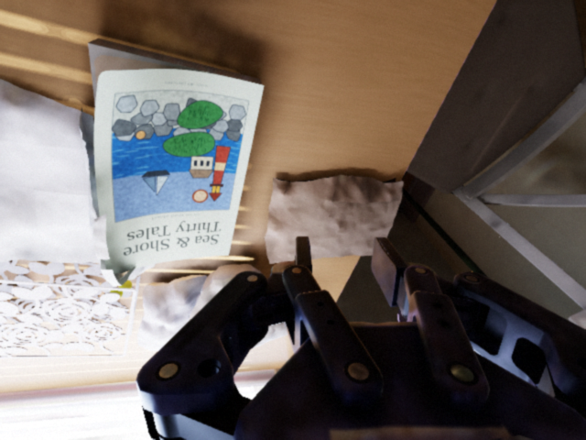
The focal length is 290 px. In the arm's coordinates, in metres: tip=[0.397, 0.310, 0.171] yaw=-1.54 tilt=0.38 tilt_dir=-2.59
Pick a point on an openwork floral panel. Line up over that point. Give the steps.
Openwork floral panel: at (25, 324)
Spot straight below the gripper: (288, 138)
Offset right in the picture ~ -0.313 m
Offset up in the picture ~ -0.182 m
Picture right, in the arm's axes = (cos(yaw), sin(yaw)) = (cos(-1.54), sin(-1.54)) = (0.031, -1.000)
Picture up, in the arm's axes = (-sin(yaw), cos(yaw)) = (1.000, 0.031)
Move = offset right * picture right + offset up * picture up = -0.313 * (0.031, -1.000) + (-0.182) * (1.000, 0.031) = (-0.192, 0.307) m
Goal = tip + move = (0.397, 0.310) + (-0.192, 0.307) = (0.205, 0.617) m
Distance to move = sqrt((-0.192)**2 + 0.307**2) = 0.362 m
Already lined up (within 0.02 m)? 0.362 >= 0.02, so no
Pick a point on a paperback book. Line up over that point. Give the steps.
Paperback book: at (163, 121)
Spot straight below the gripper: (288, 138)
Offset right in the picture ~ -0.105 m
Offset up in the picture ~ 0.039 m
Picture right, in the arm's axes = (cos(yaw), sin(yaw)) = (cos(-1.54), sin(-1.54)) = (0.031, -1.000)
Picture up, in the arm's axes = (-sin(yaw), cos(yaw)) = (1.000, 0.031)
Move = offset right * picture right + offset up * picture up = -0.105 * (0.031, -1.000) + 0.039 * (1.000, 0.031) = (0.036, 0.106) m
Goal = tip + move = (0.397, 0.310) + (0.036, 0.106) = (0.433, 0.416) m
Distance to move = sqrt(0.036**2 + 0.106**2) = 0.112 m
Already lined up (within 0.02 m)? 0.112 >= 0.02, so no
